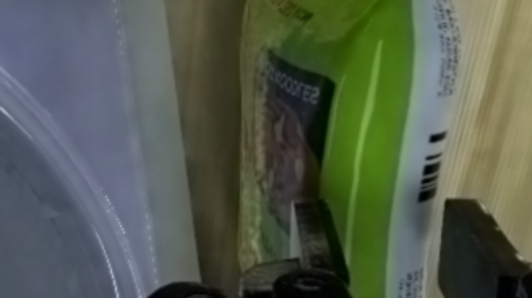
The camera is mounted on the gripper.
Say whether the spot at pixel [201, 36] is less than 8.9in from the pincer tips. Answer in JSON. -> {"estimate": true}
Is my end effector aligned on the spot at pixel [102, 169] inside 1in? Answer in JSON. -> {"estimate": false}
